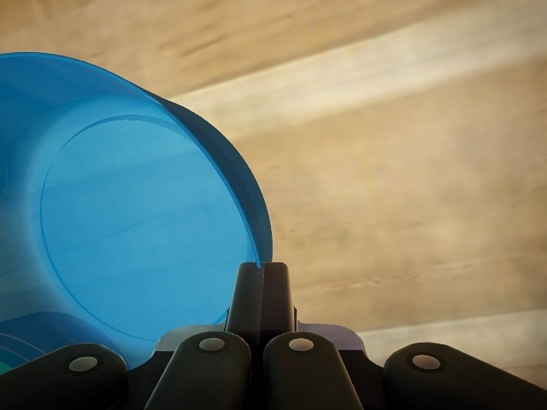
Find the depth of point (510, 153).
=> approx. 0.212 meters
Find the depth of point (280, 236).
=> approx. 0.246 meters
Find the depth of point (357, 94).
=> approx. 0.221 meters
Find the depth of point (233, 13).
=> approx. 0.227 meters
